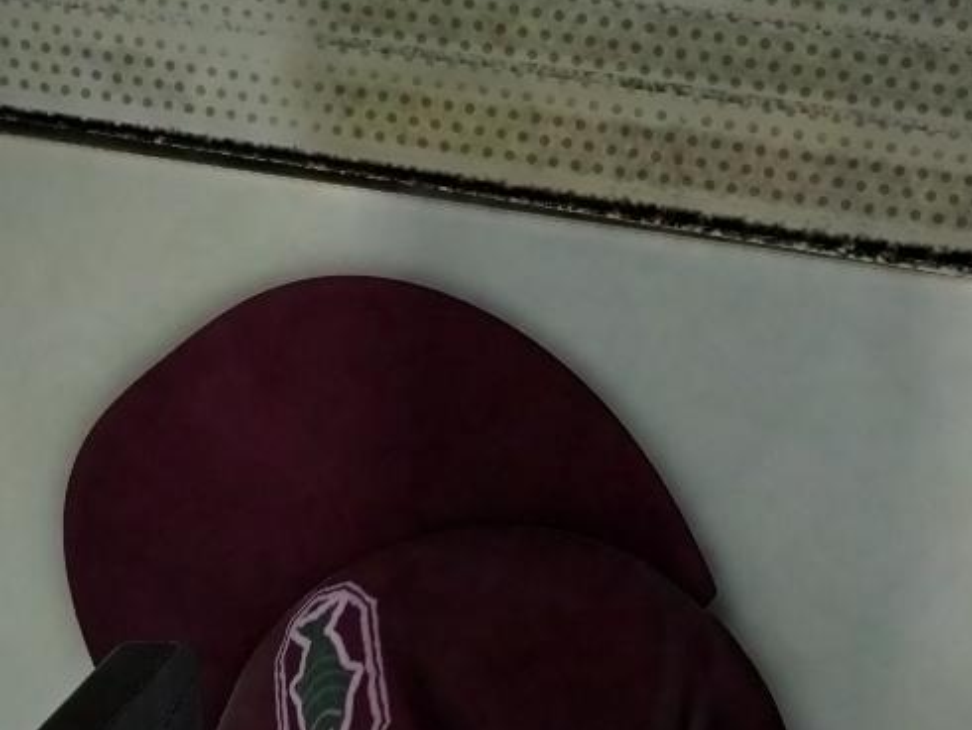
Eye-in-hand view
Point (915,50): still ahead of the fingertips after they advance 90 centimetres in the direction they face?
no
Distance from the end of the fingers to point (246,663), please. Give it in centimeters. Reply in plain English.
The gap from the gripper tips to point (246,663) is around 28.6 centimetres.
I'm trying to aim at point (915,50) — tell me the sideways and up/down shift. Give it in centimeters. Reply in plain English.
Getting the TCP in line with point (915,50) takes 10.0 centimetres right and 7.8 centimetres up.
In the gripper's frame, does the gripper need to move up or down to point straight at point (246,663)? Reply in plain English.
For pointing at point (246,663), the required vertical shift in the gripper's frame is down.
